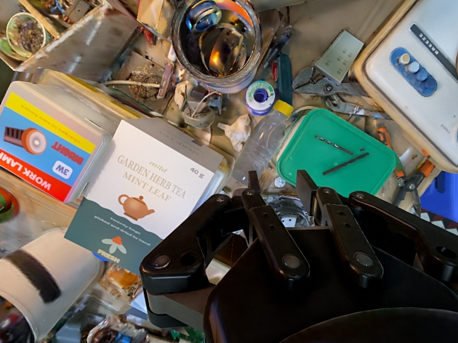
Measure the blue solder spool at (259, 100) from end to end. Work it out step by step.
Physical size: about 6.6 cm
Endpoints: (259, 80), (259, 116)
Size in the image = 116 - 80 = 36 px
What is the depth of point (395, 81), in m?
0.294
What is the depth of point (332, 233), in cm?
8.3
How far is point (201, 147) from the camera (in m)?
0.248
